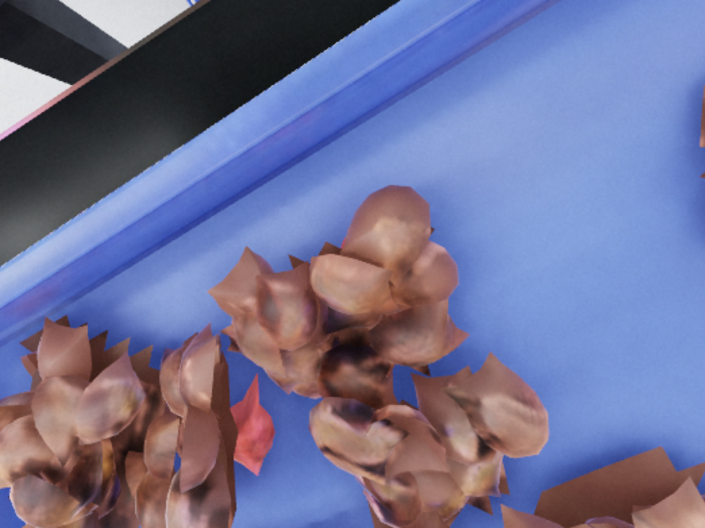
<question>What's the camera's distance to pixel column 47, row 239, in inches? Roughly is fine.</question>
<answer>5 inches or so.</answer>
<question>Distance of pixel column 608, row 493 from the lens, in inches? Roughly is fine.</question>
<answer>Depth: 9 inches.</answer>
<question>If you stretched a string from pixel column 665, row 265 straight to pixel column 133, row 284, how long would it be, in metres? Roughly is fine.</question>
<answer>Approximately 0.22 metres.</answer>
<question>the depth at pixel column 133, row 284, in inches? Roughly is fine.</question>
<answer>The depth is 8 inches.</answer>
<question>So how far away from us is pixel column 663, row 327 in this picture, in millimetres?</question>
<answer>About 216 millimetres.</answer>
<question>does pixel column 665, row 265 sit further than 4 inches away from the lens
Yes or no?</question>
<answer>yes</answer>
